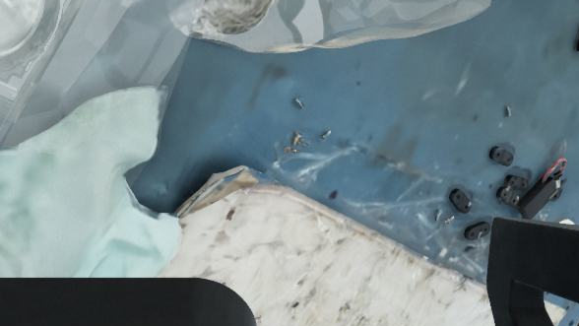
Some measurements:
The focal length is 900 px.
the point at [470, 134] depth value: 59.6 cm
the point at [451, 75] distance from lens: 57.0 cm
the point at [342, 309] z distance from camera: 57.0 cm
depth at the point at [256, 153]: 50.2 cm
